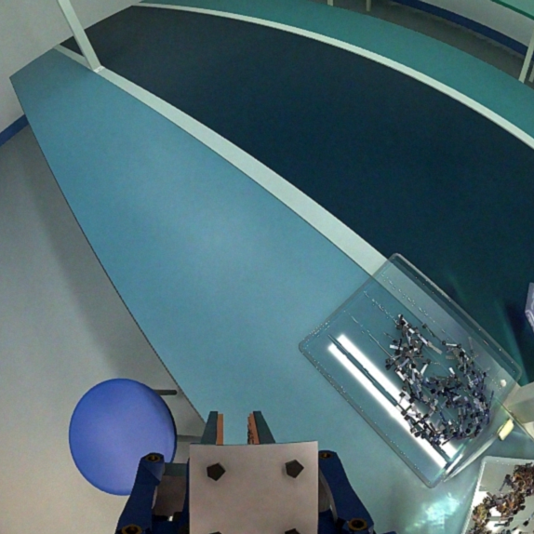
jaw tip to the clear tray at pixel (348, 363) distance: 35 centimeters
point (463, 434) sideways distance from gripper: right 34 centimeters
point (404, 394) left/right of gripper: right
